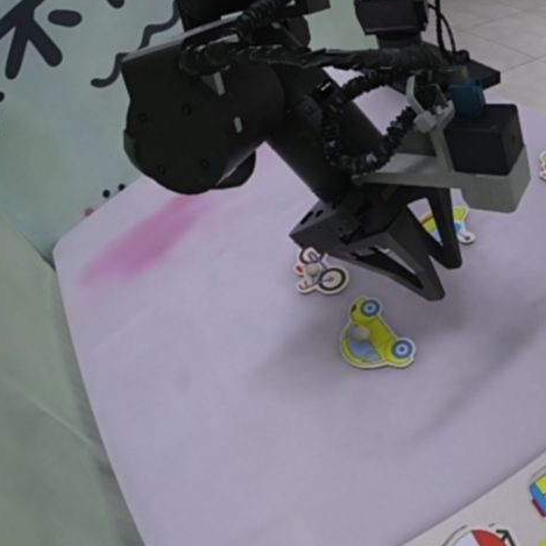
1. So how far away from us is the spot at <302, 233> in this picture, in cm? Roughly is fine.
roughly 27 centimetres
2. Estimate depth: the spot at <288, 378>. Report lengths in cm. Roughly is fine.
roughly 35 centimetres
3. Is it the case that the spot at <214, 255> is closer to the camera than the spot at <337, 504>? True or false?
false
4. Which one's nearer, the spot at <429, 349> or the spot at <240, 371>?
the spot at <429, 349>
